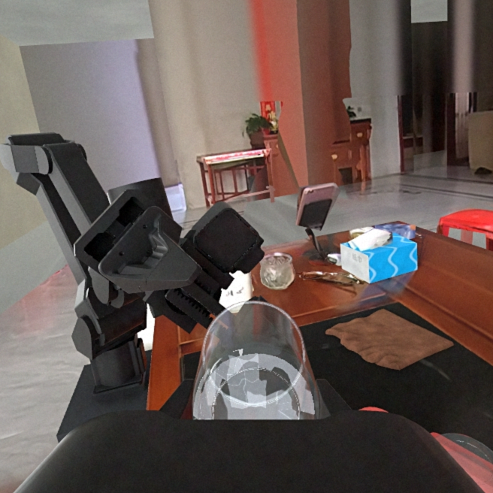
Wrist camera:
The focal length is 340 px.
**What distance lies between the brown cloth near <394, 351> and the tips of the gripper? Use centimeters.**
Distance is 42.4 cm.

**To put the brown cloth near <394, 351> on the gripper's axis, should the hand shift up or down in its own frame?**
You'd move down.

